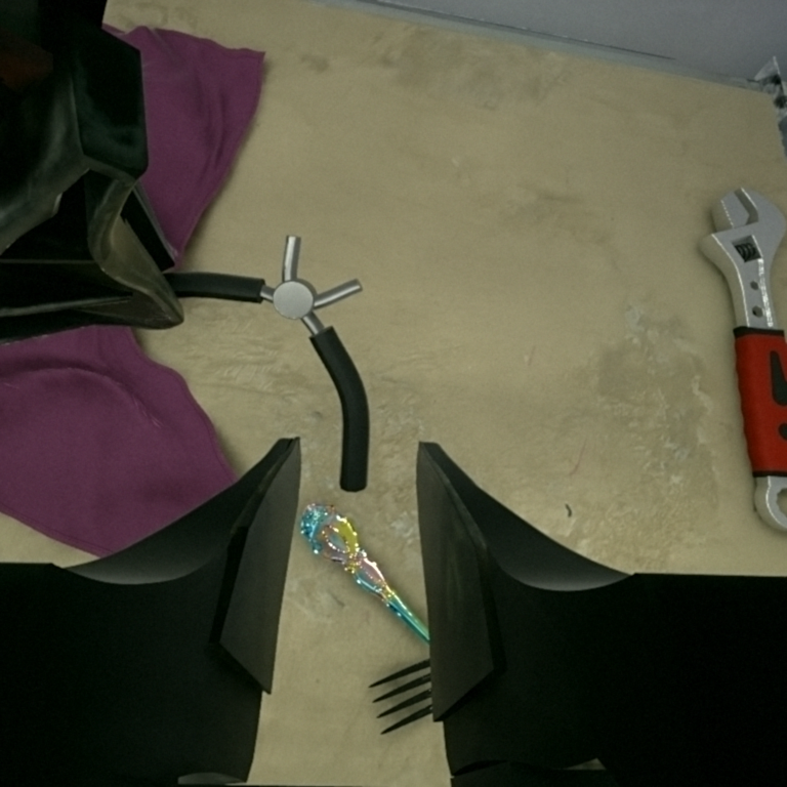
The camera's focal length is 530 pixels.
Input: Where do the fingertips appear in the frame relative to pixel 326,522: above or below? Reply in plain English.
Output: The fingertips appear above pixel 326,522 in the frame.
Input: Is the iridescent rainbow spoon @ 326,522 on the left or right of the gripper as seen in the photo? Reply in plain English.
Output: That's left.
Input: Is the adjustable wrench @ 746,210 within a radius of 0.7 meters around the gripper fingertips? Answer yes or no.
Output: Yes
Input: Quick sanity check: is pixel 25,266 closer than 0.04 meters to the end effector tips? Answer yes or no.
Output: No
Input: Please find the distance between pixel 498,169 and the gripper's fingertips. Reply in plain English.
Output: 0.320 meters from the fingertips.
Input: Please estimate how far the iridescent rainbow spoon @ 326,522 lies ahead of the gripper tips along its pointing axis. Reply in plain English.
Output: Looks like 0.041 meters.
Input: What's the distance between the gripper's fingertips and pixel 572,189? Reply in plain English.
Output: About 0.336 meters.
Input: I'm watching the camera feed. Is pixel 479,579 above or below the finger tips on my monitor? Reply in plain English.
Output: Pixel 479,579 appears below the finger tips in the frame.
